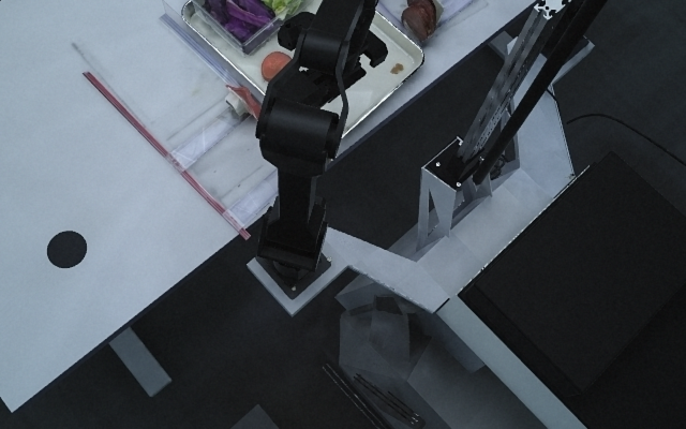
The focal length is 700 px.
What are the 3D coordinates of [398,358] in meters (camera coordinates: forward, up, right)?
(1.361, -0.282, 0.108)

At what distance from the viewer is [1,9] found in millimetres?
1199

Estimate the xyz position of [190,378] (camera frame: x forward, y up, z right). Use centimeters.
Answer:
(174.7, -41.0, -38.3)

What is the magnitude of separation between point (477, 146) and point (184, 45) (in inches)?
21.19

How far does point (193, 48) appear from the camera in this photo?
119.5 cm

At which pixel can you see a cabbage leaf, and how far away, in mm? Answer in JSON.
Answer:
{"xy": [247, 3], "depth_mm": 1203}

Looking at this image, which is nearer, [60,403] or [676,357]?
[676,357]

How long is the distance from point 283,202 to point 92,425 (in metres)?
1.142

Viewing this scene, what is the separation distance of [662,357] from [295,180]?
624 millimetres

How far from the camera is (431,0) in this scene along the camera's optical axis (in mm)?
1191

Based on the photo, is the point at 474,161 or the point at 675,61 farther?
the point at 675,61

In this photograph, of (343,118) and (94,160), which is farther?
(94,160)

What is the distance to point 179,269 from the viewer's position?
107.2 cm

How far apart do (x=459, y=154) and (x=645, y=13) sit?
1484 mm

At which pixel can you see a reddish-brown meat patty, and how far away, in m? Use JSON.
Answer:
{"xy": [422, 27], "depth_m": 1.184}

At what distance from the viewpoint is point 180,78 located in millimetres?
1178

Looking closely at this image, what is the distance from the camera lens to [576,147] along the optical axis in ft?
6.635

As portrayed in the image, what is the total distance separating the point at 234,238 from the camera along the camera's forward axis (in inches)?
43.11

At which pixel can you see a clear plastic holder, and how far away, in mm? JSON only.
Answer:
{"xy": [238, 107], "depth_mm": 1125}

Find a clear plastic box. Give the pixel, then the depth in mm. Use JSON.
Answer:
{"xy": [273, 28], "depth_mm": 1193}

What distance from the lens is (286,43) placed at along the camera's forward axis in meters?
0.943
